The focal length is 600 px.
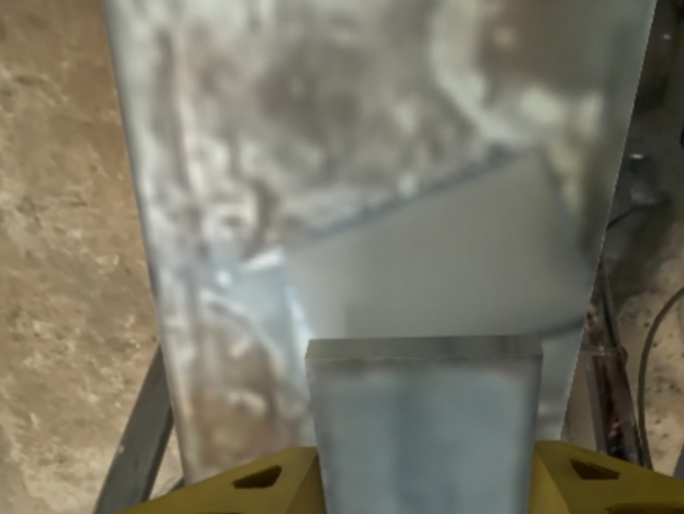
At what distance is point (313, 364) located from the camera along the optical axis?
0.260 feet

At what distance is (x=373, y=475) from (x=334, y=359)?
0.021m

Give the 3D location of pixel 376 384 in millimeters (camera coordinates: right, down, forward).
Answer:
(5, 17, 80)

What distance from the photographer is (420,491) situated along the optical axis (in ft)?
0.290

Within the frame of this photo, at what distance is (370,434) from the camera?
0.276ft

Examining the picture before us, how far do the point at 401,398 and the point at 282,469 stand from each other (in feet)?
0.061

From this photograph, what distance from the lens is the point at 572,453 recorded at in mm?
79

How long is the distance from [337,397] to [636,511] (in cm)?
4.0

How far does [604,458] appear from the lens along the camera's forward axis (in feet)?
0.251

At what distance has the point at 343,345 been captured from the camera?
0.081 metres

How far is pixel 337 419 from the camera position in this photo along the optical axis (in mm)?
83

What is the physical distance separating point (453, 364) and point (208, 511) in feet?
0.112

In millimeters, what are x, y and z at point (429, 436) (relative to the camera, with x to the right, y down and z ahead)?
(13, 25, 83)

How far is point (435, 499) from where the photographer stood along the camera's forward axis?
0.089 metres

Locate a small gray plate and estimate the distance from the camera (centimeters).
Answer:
(385, 430), 8.3 centimeters
